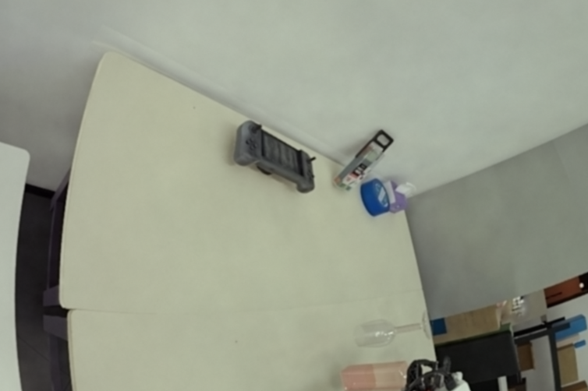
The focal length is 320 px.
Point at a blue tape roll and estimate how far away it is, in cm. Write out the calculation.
Position in the image: (373, 202)
Endpoints: (368, 180), (381, 214)
Span in pixels = √((381 - 368)² + (214 - 180)²) = 36 px
Actual span ≈ 11.6 cm
Distance from the camera = focal length × actual span / span in pixels = 320 × 11.6 / 36 = 103.1 cm
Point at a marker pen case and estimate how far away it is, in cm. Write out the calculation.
Position in the image: (373, 155)
Endpoints: (337, 187), (389, 135)
Span in pixels = √((389 - 337)² + (187 - 135)²) = 74 px
Actual span ≈ 20.1 cm
Distance from the camera = focal length × actual span / span in pixels = 320 × 20.1 / 74 = 86.9 cm
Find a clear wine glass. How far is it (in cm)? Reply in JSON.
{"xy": [370, 332], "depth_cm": 66.6}
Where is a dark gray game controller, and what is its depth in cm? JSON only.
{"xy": [292, 163], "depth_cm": 66.5}
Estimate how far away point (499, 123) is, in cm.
88.3
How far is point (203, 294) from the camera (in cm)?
43.9
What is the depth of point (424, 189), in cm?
133.0
